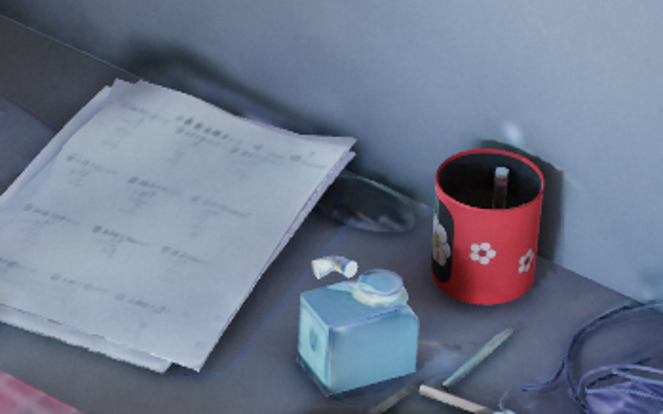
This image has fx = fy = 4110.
The depth of the white worksheets near (x=78, y=118) is 333 centimeters.
The distance from the camera to pixel (x=314, y=190) is 325 centimeters.
Looking through the camera, the red pencil cup near (x=489, y=240) is about 314 centimeters away.
In camera coordinates, pixel (x=80, y=348) has a depth of 311 centimeters.
Measured in 3D, the distance from the red pencil cup near (x=489, y=240) to the white worksheets near (x=78, y=118) is 39 centimeters.
Looking through the camera, pixel (x=289, y=242) is about 324 centimeters away.
